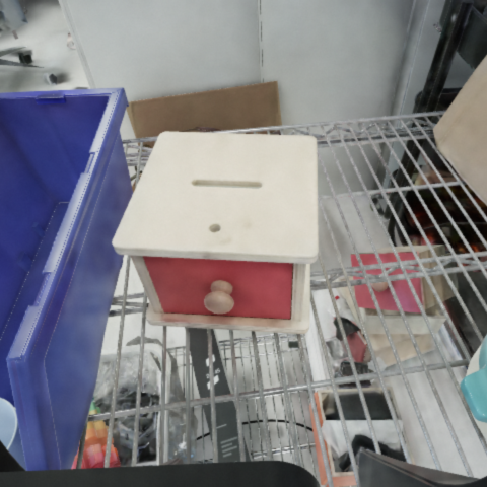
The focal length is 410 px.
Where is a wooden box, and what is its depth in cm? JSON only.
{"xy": [258, 249], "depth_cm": 28.9}
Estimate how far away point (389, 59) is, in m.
1.189
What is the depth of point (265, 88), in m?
1.191
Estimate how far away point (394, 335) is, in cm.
72.9
